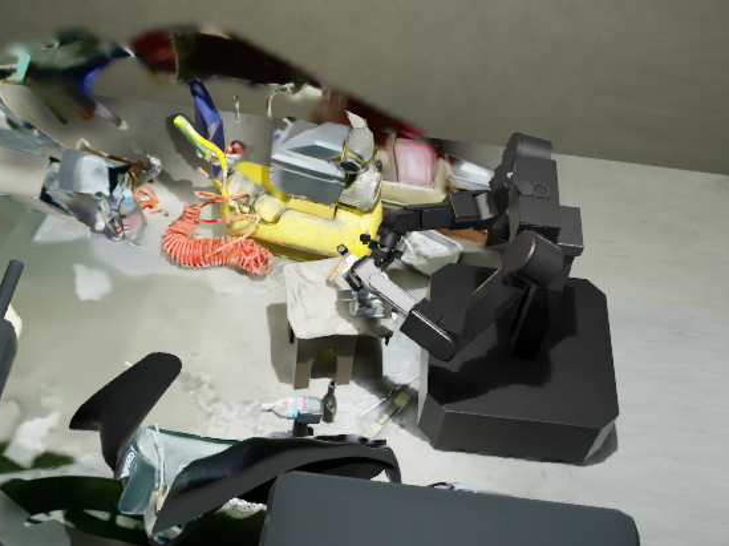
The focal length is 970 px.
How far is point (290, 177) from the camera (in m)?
3.200
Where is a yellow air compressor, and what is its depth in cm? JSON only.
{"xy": [337, 183], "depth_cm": 316.8}
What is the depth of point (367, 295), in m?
2.970
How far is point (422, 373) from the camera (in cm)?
316.7
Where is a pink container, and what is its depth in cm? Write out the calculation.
Pixel: (417, 168)
Edges: (393, 157), (434, 162)
Size in pixels = sqrt((434 - 393)^2 + (162 - 157)^2) = 41 px
True size: about 15.7 cm
Distance from the camera = focal length * true size / size in pixels = 970 * 15.7 / 41 = 371.4 cm
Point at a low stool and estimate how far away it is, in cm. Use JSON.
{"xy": [300, 372], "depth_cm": 314.5}
